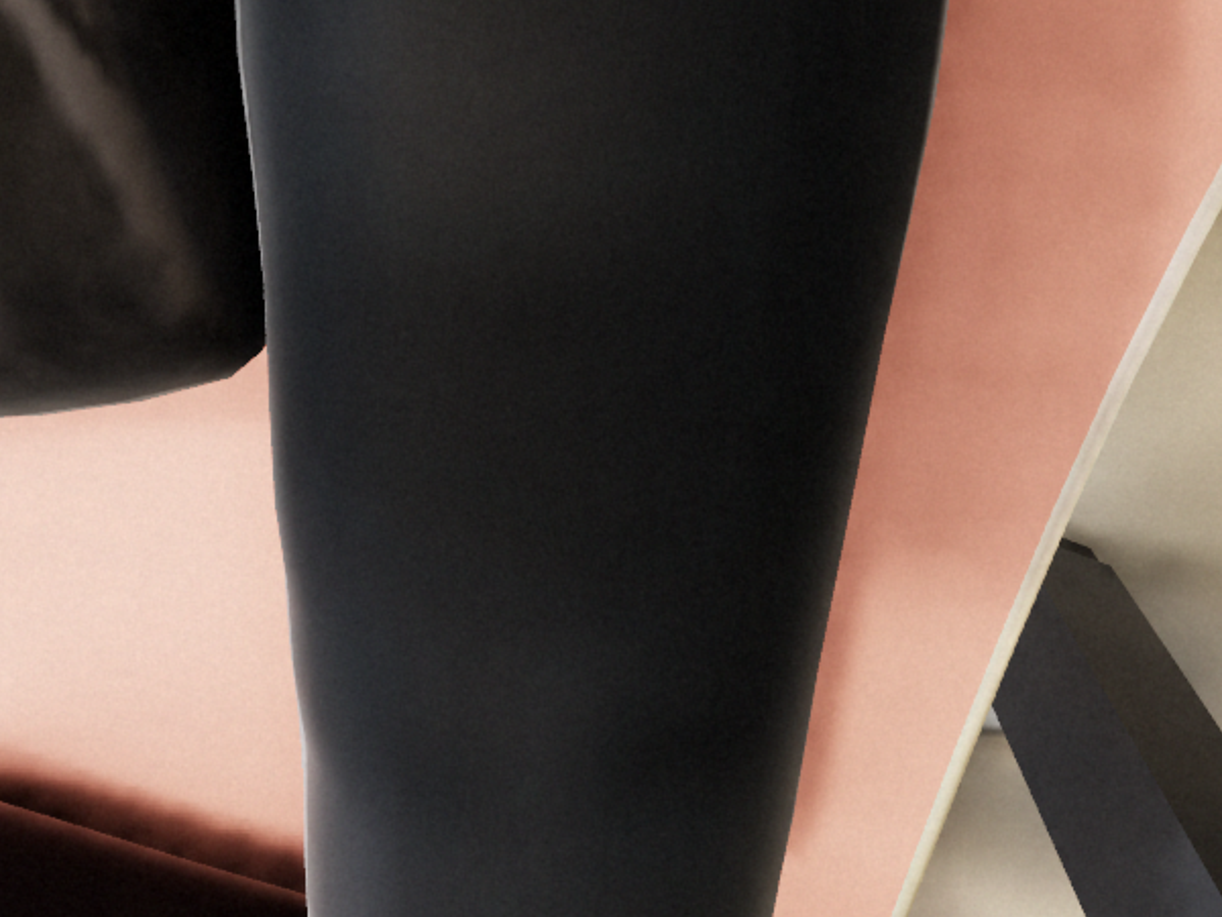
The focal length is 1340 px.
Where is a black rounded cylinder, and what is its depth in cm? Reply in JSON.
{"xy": [536, 569], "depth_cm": 13.7}
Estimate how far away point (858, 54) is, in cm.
12.2
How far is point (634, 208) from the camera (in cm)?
12.0
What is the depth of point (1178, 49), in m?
0.17
